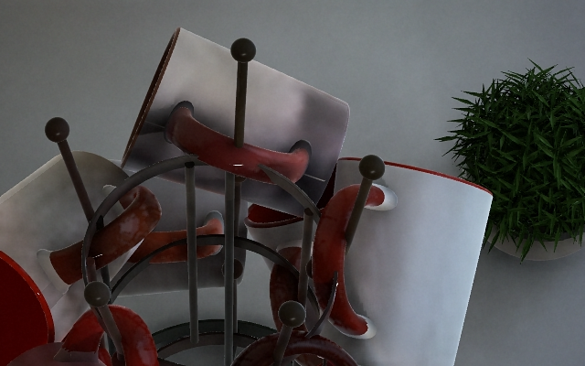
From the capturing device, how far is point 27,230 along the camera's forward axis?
1238 millimetres

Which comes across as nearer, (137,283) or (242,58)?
(242,58)

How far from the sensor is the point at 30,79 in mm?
1605

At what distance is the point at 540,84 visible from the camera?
152.5 cm

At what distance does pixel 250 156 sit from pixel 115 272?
0.122 m

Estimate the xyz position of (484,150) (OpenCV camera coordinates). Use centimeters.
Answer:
(12.4, -2.1, 150.5)

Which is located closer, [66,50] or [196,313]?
[196,313]

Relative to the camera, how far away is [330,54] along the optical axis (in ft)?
5.310

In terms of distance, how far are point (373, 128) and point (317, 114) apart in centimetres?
31.3

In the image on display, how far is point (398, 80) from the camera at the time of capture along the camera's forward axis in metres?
1.610

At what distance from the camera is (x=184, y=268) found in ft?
4.560

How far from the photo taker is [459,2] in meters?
1.639

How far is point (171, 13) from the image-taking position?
5.351 feet

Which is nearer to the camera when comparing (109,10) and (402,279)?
(402,279)

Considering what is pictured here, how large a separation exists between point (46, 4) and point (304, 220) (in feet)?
1.528

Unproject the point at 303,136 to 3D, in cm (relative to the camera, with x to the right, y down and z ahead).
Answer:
(0.6, -2.5, 127.4)

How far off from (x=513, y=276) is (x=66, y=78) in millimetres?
335
